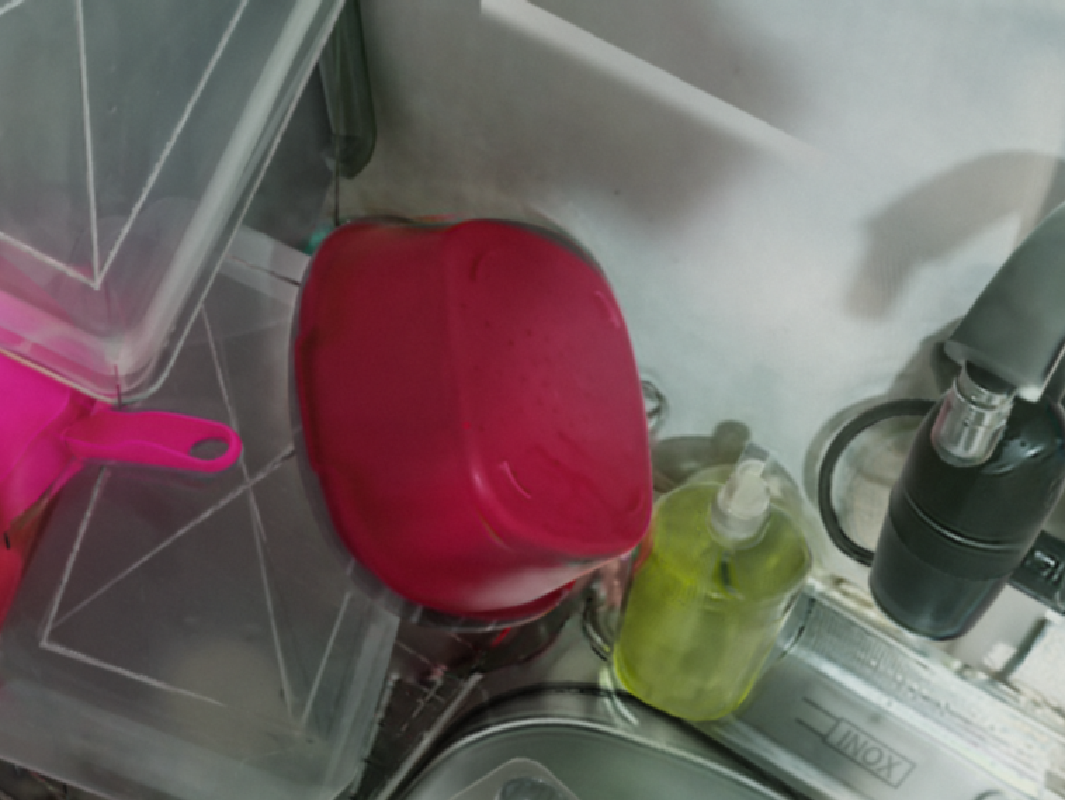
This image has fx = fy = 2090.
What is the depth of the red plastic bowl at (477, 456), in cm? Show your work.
Actual size ≈ 21.2 cm
Opposite edges: (450, 222), (487, 631)
Size in pixels = √((487 − 450)² + (631 − 222)²) = 411 px
Distance = focal length × actual size ÷ size in pixels = 2090 × 21.2 ÷ 411 = 107.8 cm
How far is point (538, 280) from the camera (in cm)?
111.2
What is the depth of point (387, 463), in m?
1.03
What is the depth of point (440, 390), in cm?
103.6
